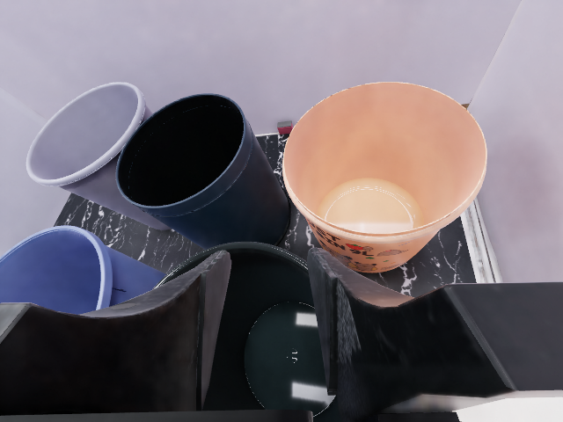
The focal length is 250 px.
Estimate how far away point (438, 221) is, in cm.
25.2
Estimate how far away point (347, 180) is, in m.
0.553
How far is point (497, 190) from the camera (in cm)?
44.5
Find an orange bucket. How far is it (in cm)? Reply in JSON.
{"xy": [382, 179], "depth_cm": 53.6}
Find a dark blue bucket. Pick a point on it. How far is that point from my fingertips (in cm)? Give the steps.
Where the fingertips would meet: at (268, 245), depth ≈ 14.0 cm
Dark blue bucket: at (206, 158), depth ≈ 56.2 cm
Forward = object depth - fingertip depth = 56.2 - 14.0 = 42.2 cm
Right of the fingertips ≈ -16.2 cm
Down from the fingertips ≈ -13.7 cm
Distance = √(forward² + right² + down²) = √(42.2² + (-16.2)² + (-13.7)²) = 47.2 cm
